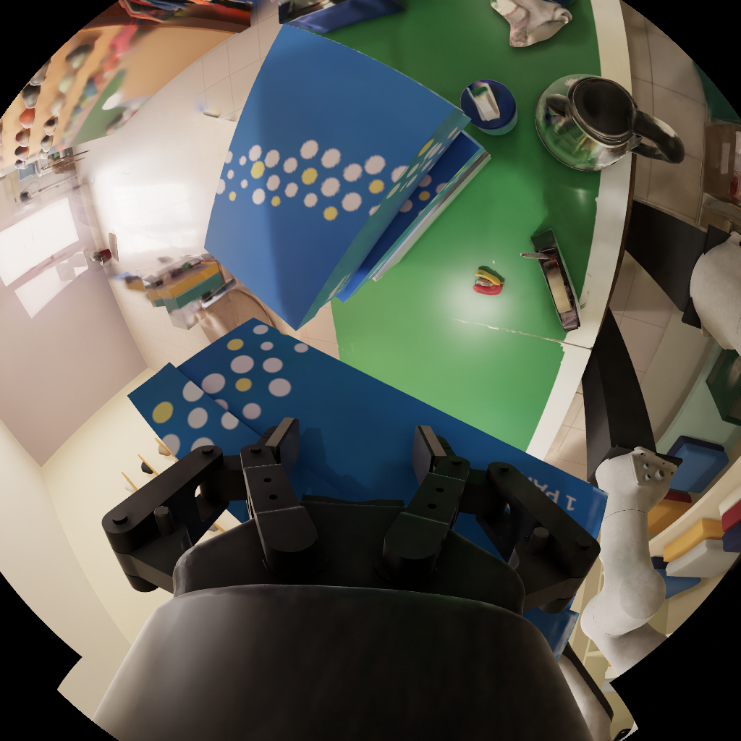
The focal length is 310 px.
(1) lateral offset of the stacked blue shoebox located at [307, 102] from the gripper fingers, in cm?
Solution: About 4.5 cm left, I think.
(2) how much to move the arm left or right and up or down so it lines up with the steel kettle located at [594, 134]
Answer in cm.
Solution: Approximately 25.8 cm right and 28.2 cm up.
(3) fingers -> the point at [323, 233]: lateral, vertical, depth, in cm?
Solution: 3.5 cm left, 14.0 cm up and 14.7 cm forward, relative to the hand.
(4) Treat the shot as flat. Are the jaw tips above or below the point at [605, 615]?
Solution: In the shot, the jaw tips are above the point at [605, 615].
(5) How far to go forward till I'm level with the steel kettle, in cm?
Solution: 10.3 cm or so.
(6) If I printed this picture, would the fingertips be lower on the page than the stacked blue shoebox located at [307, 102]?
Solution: Yes.
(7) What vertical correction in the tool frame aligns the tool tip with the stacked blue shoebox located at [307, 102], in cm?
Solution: Target offset 25.4 cm up.
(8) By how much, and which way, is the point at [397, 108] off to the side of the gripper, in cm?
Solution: My estimate is 2.9 cm right.
